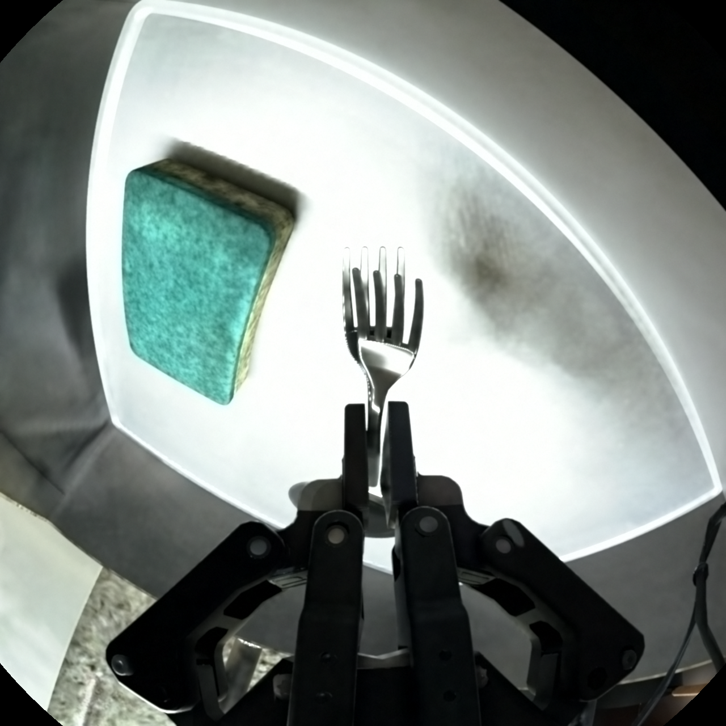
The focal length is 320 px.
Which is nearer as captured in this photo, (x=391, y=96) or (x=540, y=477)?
(x=391, y=96)

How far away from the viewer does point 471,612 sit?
0.30 meters

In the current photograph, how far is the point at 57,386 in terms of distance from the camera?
161 mm

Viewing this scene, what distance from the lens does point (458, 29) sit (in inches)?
0.50

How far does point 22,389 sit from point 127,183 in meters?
0.15

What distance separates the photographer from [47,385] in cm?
14.7

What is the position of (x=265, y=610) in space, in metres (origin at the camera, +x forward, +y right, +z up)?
(0.267, -0.105, -0.265)

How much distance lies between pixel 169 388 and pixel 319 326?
0.471 ft

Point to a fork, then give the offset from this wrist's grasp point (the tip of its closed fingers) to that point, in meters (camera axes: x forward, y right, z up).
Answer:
(379, 368), offset (-0.025, 0.001, 0.018)

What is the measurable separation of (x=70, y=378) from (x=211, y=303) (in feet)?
0.57

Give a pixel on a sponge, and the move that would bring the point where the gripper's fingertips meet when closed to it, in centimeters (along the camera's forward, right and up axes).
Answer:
(178,267), offset (-0.2, -7.5, 5.6)

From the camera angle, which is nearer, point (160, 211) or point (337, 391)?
point (160, 211)

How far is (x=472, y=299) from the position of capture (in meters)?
0.11

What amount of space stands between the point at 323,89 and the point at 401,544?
0.13 meters

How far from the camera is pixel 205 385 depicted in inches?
5.97

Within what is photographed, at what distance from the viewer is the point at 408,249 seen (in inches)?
4.21

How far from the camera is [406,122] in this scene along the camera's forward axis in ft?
0.26

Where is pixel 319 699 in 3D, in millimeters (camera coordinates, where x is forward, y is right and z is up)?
(36, -8, -61)

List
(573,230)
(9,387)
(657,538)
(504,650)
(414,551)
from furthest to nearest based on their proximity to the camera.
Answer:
(504,650), (657,538), (9,387), (573,230), (414,551)
